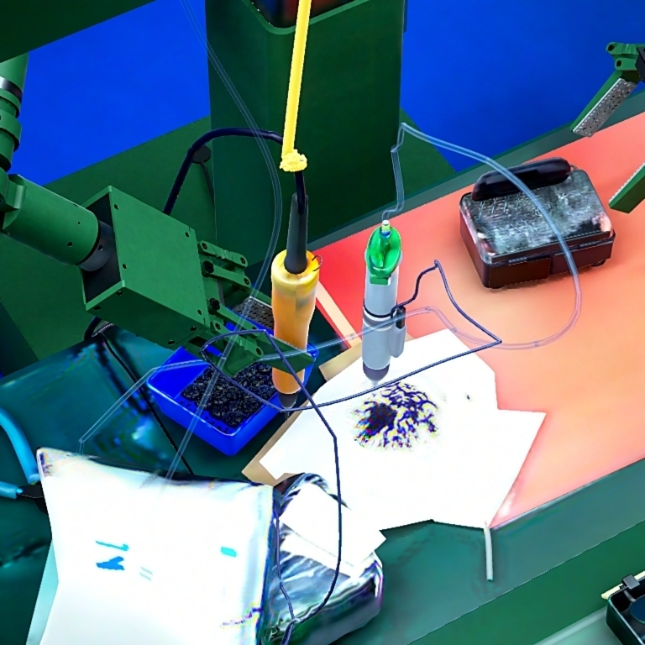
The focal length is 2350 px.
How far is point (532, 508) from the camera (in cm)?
193.5
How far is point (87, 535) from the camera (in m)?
1.792
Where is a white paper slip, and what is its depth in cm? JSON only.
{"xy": [302, 518], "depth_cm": 186.2}
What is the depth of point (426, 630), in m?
1.863
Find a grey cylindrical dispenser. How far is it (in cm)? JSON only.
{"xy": [380, 246], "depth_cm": 177.6}
